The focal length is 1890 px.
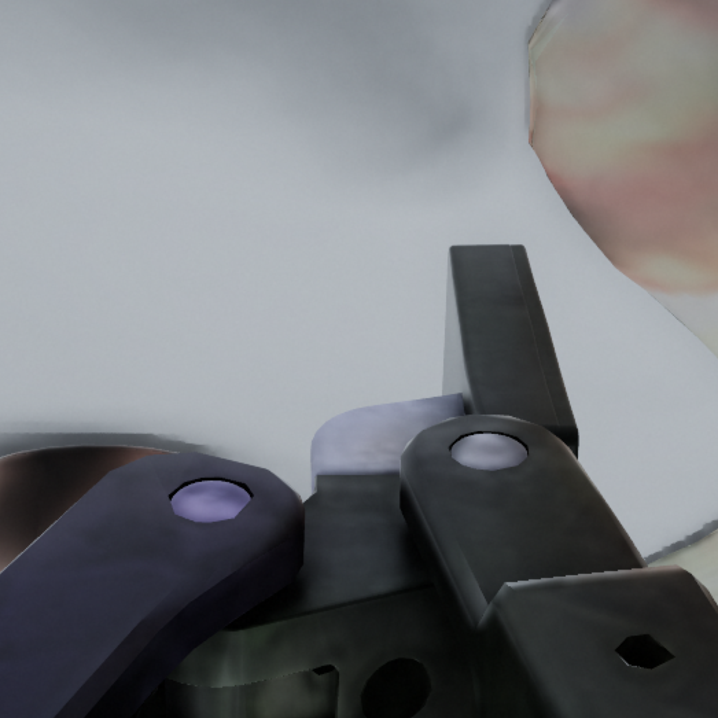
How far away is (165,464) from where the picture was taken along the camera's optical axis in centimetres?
12.4

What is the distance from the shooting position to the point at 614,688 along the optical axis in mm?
95

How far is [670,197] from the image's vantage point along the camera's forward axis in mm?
178

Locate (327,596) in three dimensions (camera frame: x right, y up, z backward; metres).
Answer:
(-0.002, -0.015, -0.120)

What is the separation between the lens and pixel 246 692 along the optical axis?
0.401 feet

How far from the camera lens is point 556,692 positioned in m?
0.095

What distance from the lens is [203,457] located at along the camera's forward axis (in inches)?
4.92

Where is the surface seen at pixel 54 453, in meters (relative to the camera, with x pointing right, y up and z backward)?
(-0.040, -0.012, -0.249)

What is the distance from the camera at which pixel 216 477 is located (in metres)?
0.123

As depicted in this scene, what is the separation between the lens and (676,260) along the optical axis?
191mm

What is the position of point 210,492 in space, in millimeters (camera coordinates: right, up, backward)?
(-9, -8, -121)

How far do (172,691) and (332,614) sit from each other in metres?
0.012

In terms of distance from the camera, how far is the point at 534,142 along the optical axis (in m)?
0.169
